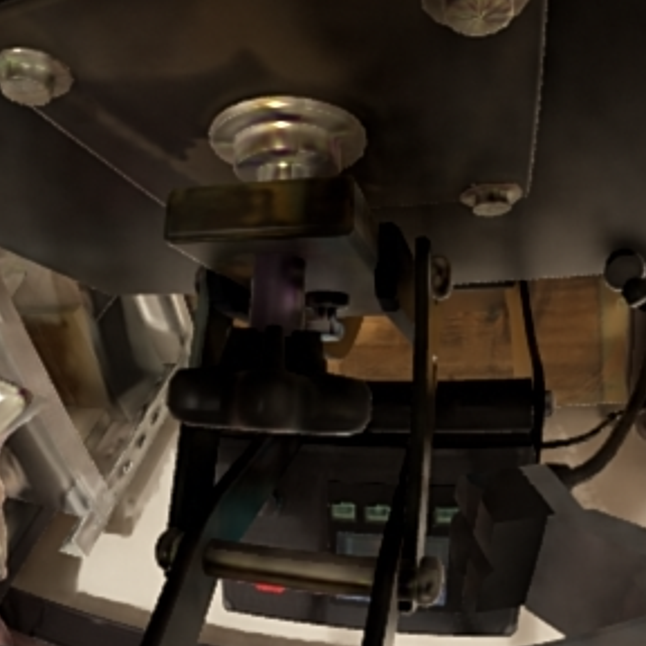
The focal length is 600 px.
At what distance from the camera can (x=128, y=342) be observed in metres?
0.603

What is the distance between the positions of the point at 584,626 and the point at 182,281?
294 mm

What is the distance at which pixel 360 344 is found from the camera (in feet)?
1.873

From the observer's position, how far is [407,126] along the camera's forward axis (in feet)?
0.487

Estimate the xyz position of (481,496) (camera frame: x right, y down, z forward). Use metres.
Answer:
(0.024, 0.027, 0.089)

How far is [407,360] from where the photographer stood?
1.876 ft

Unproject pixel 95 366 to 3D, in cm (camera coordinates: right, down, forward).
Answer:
(-21.9, 4.7, 55.9)

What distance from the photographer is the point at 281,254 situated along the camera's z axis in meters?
0.150

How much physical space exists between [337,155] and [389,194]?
48mm

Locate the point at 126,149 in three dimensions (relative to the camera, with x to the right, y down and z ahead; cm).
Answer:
(-5.7, -4.9, 16.2)

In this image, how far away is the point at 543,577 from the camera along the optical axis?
8.1 cm

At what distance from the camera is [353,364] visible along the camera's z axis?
589 mm

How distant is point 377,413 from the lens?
0.269m

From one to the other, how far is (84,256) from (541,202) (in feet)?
0.724

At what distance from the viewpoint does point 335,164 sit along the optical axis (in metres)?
0.148

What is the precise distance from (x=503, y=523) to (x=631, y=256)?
21.9 centimetres

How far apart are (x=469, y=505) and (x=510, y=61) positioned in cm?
9.0

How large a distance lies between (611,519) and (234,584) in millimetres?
258
